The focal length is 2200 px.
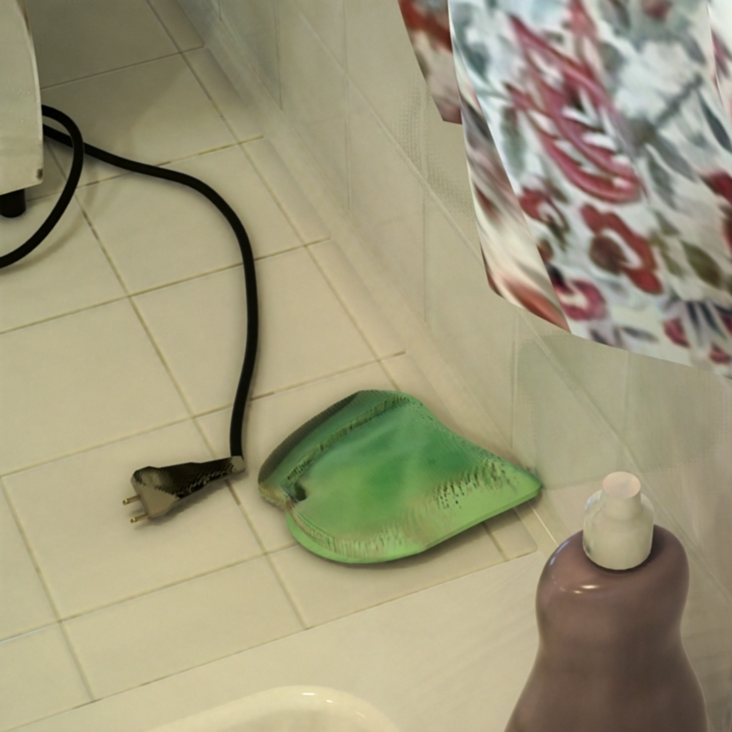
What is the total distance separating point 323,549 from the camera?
1118 millimetres

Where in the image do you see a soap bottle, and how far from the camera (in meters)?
(625, 675), 0.855 meters

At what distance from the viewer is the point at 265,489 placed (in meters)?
1.149

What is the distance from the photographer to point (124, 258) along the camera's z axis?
51.53 inches

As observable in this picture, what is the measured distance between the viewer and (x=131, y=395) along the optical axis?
1.221m

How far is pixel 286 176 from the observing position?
1.363 m

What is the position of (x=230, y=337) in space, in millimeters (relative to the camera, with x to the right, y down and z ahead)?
(-77, -16, 1254)

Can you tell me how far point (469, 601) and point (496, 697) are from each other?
2.47 inches

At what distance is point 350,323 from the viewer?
49.62 inches

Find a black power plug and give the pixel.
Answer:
(171, 481)

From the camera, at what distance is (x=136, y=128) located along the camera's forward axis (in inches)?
55.28

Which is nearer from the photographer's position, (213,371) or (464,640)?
(464,640)

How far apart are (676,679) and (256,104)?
25.31 inches

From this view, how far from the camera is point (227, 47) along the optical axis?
4.790 feet

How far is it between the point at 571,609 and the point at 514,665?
9.78 inches

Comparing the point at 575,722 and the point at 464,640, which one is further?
the point at 464,640

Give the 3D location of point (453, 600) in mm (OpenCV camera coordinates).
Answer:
(44, 118, 1104)

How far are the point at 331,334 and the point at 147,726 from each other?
11.46 inches

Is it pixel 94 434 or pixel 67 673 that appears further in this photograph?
pixel 94 434
